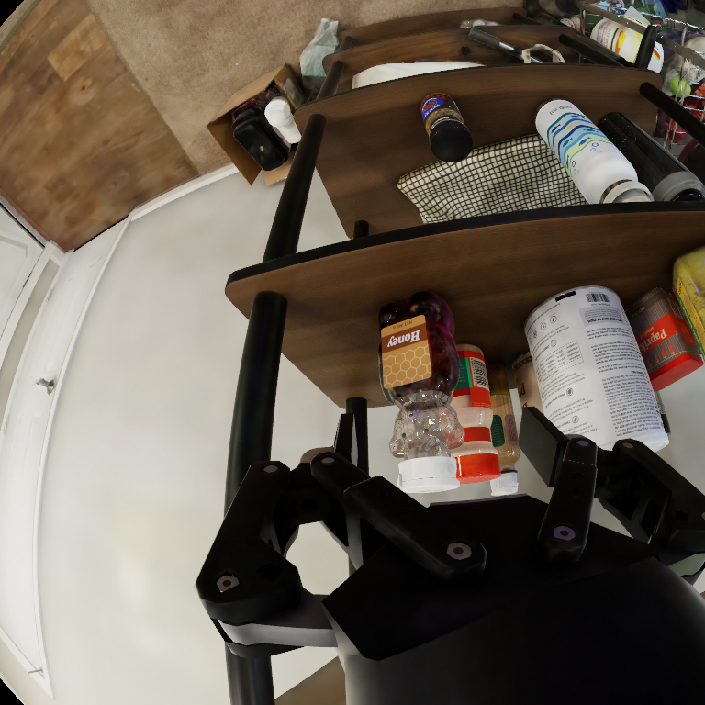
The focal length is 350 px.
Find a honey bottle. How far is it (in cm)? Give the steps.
Position in the image: (419, 330)
Edge pixels: (380, 378), (459, 372)
Span in the image = sqrt((459 - 380)^2 + (378 - 372)^2) = 79 px
Real span ≈ 6.0 cm
Distance from the camera = focal length * real span / span in the image = 350 * 6.0 / 79 = 26.6 cm
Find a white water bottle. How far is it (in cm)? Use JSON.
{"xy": [608, 166], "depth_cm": 30.9}
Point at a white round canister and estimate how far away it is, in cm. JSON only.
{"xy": [613, 373], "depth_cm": 23.1}
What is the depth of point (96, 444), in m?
0.710
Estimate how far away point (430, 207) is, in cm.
59.0
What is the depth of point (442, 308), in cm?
26.9
